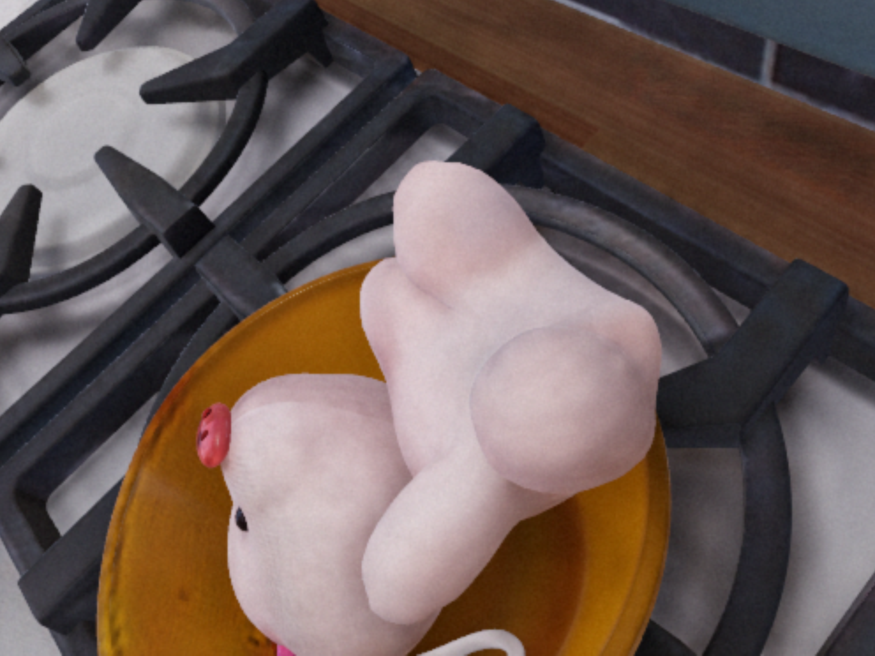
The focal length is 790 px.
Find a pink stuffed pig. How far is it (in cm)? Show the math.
Position in the image: (320, 561)
Edge pixels: (257, 627), (569, 264)
Size in the image = sqrt((569 - 257)^2 + (627 - 264)^2) = 479 px
True size ≈ 6.1 cm
Distance from the camera = focal length * true size / size in the image = 790 * 6.1 / 479 = 10.1 cm
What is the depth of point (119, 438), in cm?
16.9
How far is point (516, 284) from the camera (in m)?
0.097
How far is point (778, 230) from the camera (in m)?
0.167
